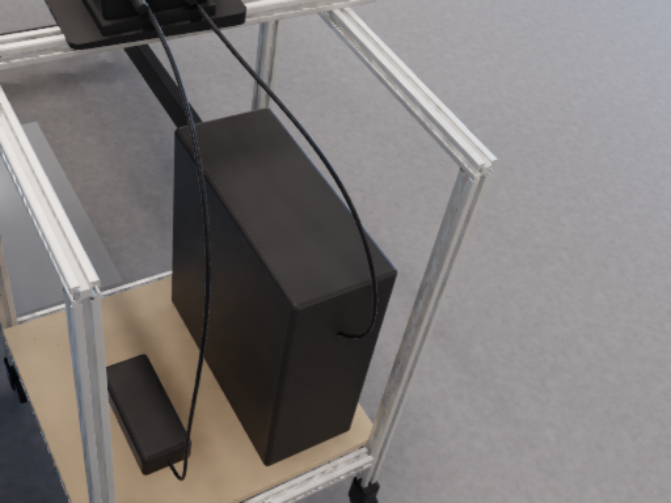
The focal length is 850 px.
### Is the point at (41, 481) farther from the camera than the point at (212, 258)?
yes

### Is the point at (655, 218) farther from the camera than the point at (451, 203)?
yes

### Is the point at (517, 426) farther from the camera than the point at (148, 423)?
yes

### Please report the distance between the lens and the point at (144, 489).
92.6 cm

